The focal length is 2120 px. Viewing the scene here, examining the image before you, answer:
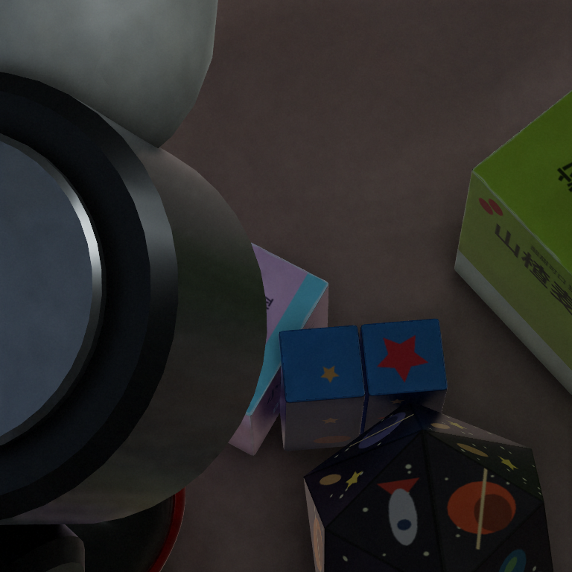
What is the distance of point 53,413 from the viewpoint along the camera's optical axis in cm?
28.8

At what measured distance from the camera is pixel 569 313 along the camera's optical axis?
0.541m

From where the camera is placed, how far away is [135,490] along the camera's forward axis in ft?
1.036

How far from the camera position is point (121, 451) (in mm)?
291

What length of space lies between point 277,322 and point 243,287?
0.749 ft

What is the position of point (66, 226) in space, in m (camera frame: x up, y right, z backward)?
(0.008, -0.030, -0.286)

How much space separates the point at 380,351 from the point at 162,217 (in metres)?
0.262

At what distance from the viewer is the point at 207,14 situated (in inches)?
12.50

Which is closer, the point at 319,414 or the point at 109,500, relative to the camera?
the point at 109,500

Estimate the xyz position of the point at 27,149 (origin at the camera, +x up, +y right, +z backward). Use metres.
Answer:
(0.019, -0.035, -0.289)

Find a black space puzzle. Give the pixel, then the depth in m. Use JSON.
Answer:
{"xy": [370, 491], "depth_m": 0.515}

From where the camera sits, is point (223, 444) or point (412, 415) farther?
point (412, 415)

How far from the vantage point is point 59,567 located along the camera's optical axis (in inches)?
13.24

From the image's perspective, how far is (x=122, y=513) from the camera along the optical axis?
1.092 feet

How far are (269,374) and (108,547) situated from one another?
6.2 cm

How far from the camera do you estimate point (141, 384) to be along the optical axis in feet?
0.941

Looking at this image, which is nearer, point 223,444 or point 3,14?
point 3,14

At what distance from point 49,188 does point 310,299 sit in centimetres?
27.1
